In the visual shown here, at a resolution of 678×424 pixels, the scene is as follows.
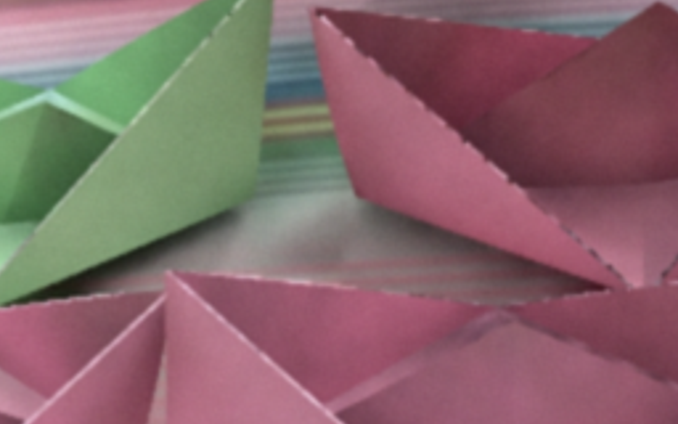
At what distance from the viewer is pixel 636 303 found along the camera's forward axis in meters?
0.37

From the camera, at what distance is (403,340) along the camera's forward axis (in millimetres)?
378

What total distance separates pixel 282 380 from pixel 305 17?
93 mm

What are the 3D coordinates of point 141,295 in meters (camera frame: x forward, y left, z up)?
(0.356, 0.020, -0.008)

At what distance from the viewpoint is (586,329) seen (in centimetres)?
37.8

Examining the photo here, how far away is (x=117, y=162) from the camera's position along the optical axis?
390 mm

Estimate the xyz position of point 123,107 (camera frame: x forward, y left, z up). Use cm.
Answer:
(41.9, 2.6, 1.2)

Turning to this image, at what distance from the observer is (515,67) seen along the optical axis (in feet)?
1.34

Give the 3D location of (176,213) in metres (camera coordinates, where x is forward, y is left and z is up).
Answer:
(0.399, 0.018, 0.000)

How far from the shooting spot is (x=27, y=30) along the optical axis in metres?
0.44

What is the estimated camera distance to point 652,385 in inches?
14.07

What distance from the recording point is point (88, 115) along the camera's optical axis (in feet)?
1.39

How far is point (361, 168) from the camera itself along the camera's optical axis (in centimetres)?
39.9
